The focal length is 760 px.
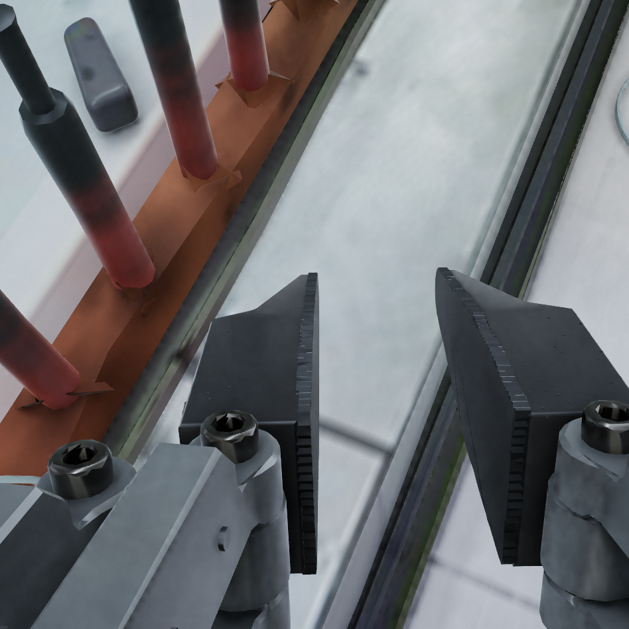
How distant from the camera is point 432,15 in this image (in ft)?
1.25

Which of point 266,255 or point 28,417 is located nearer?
point 28,417

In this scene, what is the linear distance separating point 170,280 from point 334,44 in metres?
0.16

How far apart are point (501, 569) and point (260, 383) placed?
1.300ft

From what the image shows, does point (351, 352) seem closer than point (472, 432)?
No

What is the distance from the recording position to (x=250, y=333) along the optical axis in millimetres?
97

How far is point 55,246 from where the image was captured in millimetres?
317

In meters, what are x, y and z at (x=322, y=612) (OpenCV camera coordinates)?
(0.003, 0.103, 0.265)

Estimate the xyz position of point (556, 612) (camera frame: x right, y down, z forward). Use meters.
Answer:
(0.024, 0.030, 0.077)

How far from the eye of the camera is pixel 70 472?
6.4 centimetres

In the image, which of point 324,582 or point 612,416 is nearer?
point 612,416

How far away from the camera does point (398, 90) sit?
0.36m

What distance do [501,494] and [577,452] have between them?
0.02m

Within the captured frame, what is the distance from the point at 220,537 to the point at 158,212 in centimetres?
25.4

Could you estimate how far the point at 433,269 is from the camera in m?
0.32

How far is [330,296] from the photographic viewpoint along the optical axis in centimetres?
31.6

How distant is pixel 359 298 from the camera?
1.034ft
